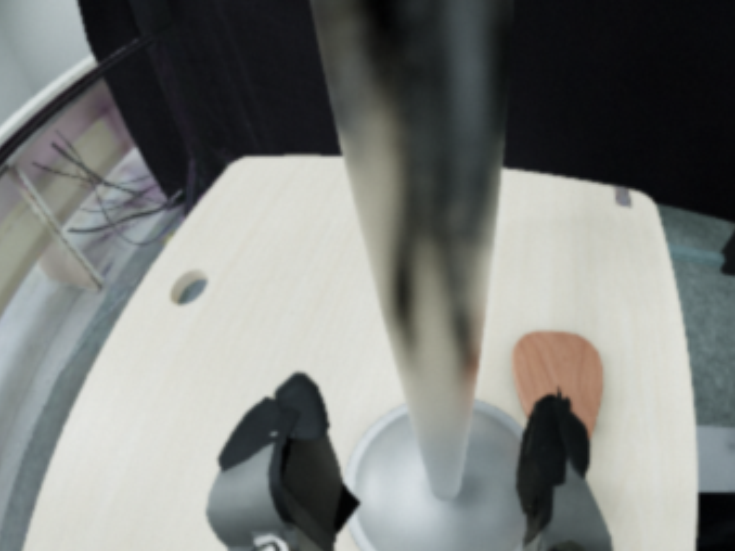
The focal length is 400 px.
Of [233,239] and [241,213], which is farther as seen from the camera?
[241,213]

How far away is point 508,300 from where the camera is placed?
1.124 ft

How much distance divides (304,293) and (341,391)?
11.4 cm

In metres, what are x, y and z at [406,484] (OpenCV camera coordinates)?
(0.023, 0.140, 0.240)

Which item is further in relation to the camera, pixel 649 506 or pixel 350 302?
pixel 350 302

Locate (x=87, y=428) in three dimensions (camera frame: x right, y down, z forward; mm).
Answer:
(-303, 149, 329)

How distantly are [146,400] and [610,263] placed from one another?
48.5 cm

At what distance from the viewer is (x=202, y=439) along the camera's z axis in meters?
0.305

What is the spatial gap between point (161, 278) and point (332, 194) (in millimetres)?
236

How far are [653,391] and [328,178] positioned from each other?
1.449 feet

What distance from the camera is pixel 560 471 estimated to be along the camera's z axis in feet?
0.270

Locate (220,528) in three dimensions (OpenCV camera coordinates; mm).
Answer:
(-34, 53, 71)

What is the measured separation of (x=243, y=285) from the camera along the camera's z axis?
1.351ft

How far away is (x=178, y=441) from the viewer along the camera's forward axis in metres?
0.307

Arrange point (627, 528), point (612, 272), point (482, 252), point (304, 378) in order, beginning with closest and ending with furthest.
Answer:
point (482, 252)
point (304, 378)
point (627, 528)
point (612, 272)

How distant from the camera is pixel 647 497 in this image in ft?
0.673

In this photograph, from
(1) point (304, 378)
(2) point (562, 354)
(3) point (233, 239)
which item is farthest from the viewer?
(3) point (233, 239)

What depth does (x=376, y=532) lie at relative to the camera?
0.753ft

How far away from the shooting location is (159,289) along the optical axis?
436 millimetres

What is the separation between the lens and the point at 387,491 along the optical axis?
24.2 cm

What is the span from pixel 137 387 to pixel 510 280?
387 millimetres
